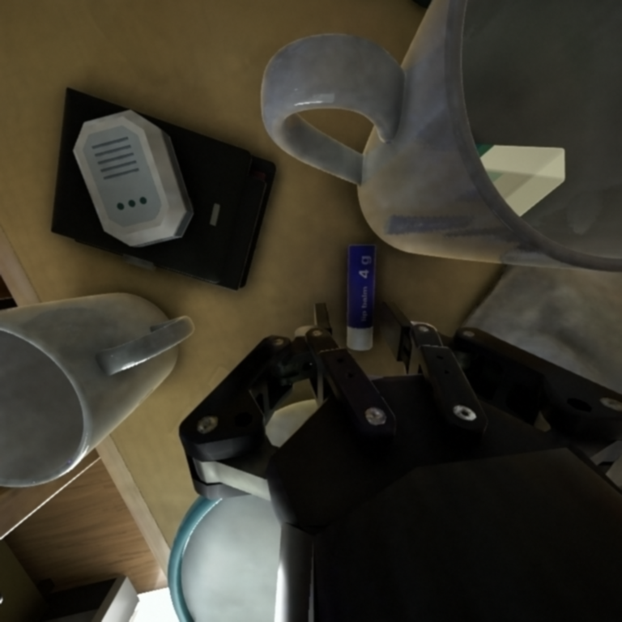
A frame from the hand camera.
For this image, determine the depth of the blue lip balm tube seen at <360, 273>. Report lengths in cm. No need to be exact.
16
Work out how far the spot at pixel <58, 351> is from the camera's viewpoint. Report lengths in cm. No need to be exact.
10
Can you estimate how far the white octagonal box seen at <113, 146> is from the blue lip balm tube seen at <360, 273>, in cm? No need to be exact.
14
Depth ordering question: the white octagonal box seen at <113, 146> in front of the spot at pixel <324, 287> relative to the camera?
Yes
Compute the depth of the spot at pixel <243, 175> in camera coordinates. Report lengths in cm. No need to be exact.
15
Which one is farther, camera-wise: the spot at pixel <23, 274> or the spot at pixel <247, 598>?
spot at pixel <23, 274>
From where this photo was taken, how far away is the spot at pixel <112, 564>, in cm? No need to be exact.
123
